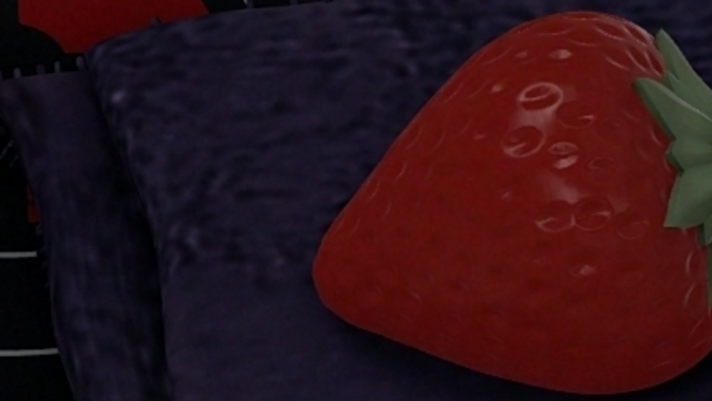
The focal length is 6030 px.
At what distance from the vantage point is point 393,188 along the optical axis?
0.636 metres

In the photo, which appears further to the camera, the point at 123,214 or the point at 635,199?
the point at 123,214

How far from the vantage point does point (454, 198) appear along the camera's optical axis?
628mm

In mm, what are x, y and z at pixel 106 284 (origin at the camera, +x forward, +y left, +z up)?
(663, 27, -9)

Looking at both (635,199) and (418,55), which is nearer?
(635,199)

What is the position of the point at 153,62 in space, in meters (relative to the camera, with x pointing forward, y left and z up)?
(0.678, 0.023, 0.015)

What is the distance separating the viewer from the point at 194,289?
2.145ft

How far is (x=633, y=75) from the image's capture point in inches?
24.77

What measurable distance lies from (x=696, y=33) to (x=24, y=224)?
79 millimetres

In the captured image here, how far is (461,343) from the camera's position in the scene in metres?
0.636

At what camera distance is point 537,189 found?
0.622m

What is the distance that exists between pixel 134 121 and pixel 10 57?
0.032 m

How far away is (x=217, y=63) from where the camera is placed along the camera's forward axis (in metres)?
0.678

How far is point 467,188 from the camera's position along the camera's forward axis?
0.627 m
